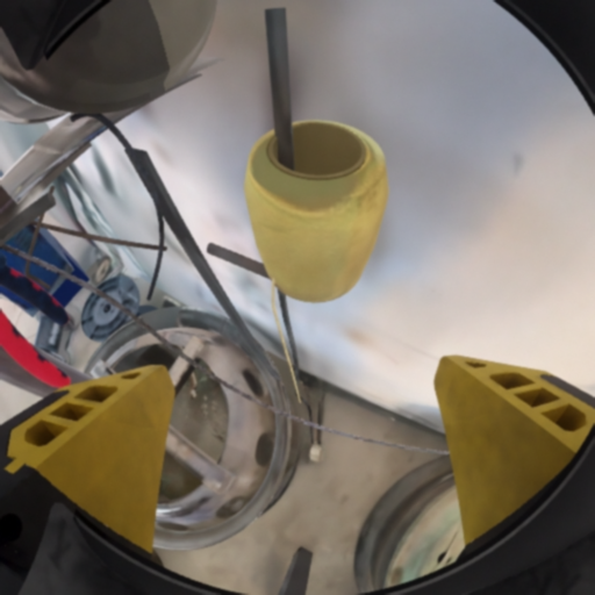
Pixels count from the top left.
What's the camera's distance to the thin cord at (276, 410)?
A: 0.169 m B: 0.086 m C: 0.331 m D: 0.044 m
C
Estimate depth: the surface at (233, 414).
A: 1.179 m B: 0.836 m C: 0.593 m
C
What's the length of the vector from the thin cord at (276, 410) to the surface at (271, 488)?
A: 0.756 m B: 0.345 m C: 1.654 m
B
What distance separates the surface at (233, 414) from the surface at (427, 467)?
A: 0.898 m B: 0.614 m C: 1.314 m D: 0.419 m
B
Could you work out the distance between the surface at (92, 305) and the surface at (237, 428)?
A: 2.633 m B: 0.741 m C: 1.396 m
B
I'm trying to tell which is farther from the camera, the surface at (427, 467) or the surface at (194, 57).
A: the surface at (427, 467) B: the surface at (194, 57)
A
